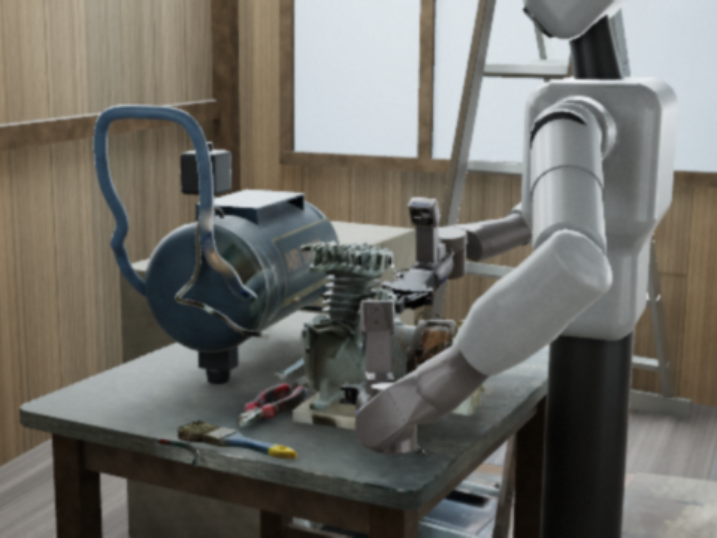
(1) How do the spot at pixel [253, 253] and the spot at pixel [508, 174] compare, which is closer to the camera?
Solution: The spot at pixel [253, 253]
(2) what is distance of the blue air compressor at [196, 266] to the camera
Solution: 1.83 metres
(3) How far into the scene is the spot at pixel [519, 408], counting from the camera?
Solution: 1.88 metres
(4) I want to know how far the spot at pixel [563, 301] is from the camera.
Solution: 1.27 metres
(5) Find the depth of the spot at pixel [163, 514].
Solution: 2.92 metres
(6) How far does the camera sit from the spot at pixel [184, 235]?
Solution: 1.87 metres
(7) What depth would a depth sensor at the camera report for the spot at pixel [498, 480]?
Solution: 3.32 metres
